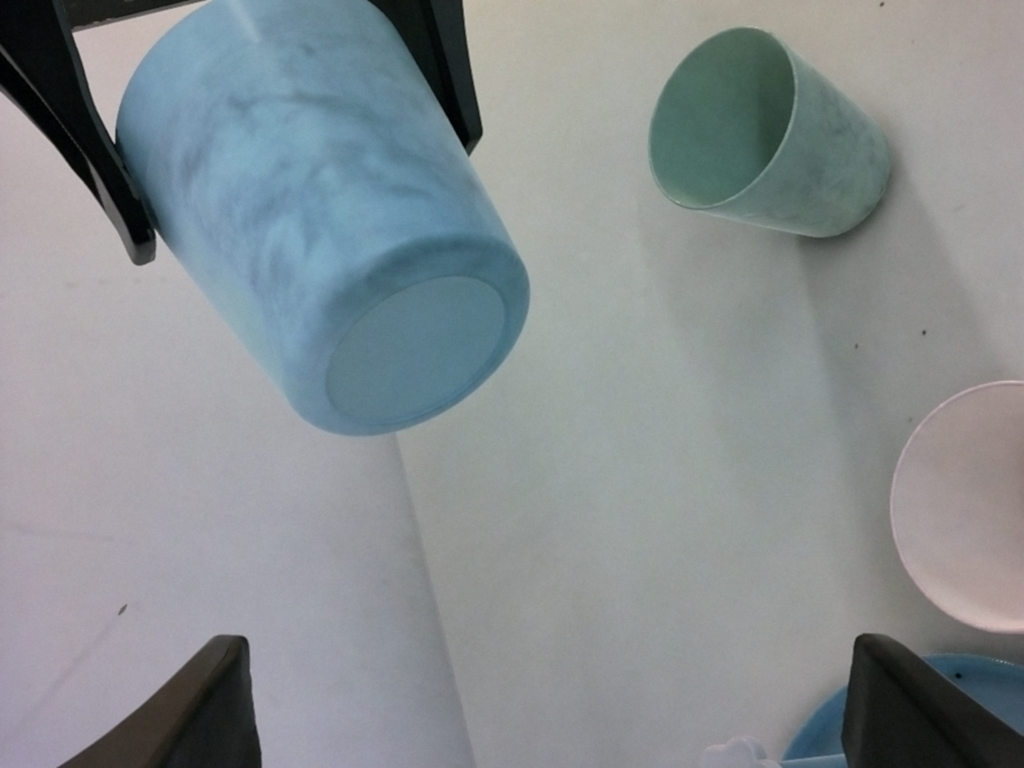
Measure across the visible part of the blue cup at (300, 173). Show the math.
Actual span: about 10.2 cm
Edge pixels: (203, 5), (440, 413)
Span in pixels = sqrt((440 - 203)^2 + (413 - 5)^2) = 472 px
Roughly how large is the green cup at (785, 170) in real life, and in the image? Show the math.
Actual span: about 10.1 cm
Edge pixels: (672, 74), (852, 227)
Span in pixels = sqrt((852 - 672)^2 + (227 - 74)^2) = 236 px
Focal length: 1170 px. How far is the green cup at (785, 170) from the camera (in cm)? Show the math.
Depth = focal length * actual span / span in pixels = 1170 * 10.1 / 236 = 50.1 cm
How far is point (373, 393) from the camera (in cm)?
24.6
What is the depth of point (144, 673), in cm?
54.9
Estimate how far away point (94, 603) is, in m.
0.554
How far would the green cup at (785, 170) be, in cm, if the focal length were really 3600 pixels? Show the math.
Depth = focal length * actual span / span in pixels = 3600 * 10.1 / 236 = 154.1 cm
